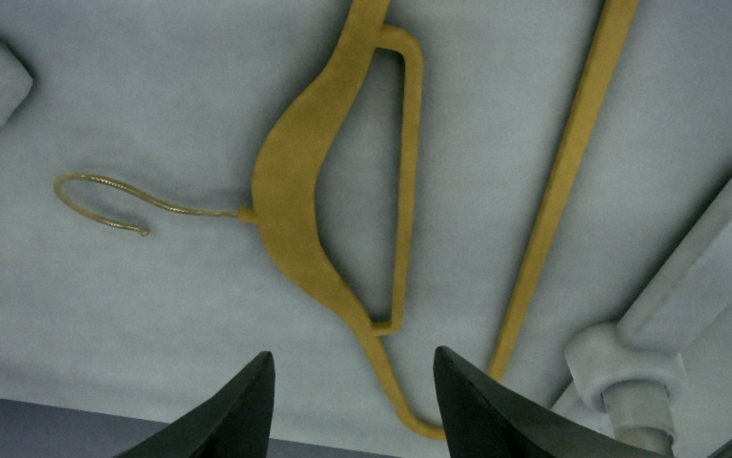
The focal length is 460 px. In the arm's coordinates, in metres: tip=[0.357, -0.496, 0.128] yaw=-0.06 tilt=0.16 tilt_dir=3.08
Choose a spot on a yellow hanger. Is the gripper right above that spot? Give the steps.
Yellow hanger: at (294, 208)
Where the gripper would land: (382, 182)
Error right in the image ≈ -0.037 m
Error up in the image ≈ -0.007 m
Image right, in the arm's axes = (cos(yaw), sin(yaw)) = (cos(-0.06), sin(-0.06)) = (0.998, -0.060)
Image up, in the arm's axes = (-sin(yaw), cos(yaw)) = (0.060, 0.998)
Move = error right × image right + error up × image up = -0.037 × (0.998, -0.060) + (-0.007) × (0.060, 0.998) = (-0.037, -0.005) m
Target = tip + move = (0.357, -0.496) + (-0.037, -0.005) = (0.320, -0.501) m
Distance to move = √((-0.037)² + (-0.005)²) = 0.037 m
Lined up (within 0.02 m)? 0.037 ≥ 0.02, so no
